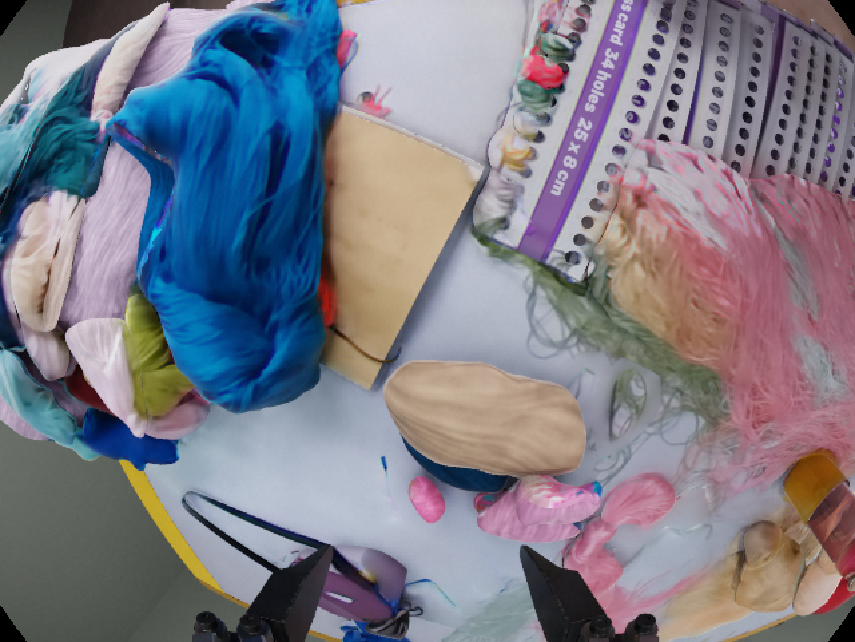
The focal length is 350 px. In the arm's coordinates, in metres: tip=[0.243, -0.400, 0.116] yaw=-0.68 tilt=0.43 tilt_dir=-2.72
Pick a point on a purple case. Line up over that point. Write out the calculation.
Purple case: at (382, 578)
Going straight down, the gripper lands at: (456, 424)
Gap right in the image: about -0.087 m
Gap up in the image: about -0.299 m
Image right, in the arm's axes = (cos(yaw), sin(yaw)) = (cos(-0.68), sin(-0.68)) = (0.778, -0.629)
Image up, in the arm's axes = (-sin(yaw), cos(yaw)) = (0.629, 0.778)
Move = gap right * image right + gap up * image up = -0.087 * (0.778, -0.629) + (-0.299) * (0.629, 0.778) = (-0.256, -0.178) m
Goal = tip + move = (0.243, -0.400) + (-0.256, -0.178) = (-0.013, -0.578) m
Distance to move = sqrt((-0.256)^2 + (-0.178)^2) = 0.312 m
Already lined up (within 0.02 m)? 0.312 >= 0.02, so no
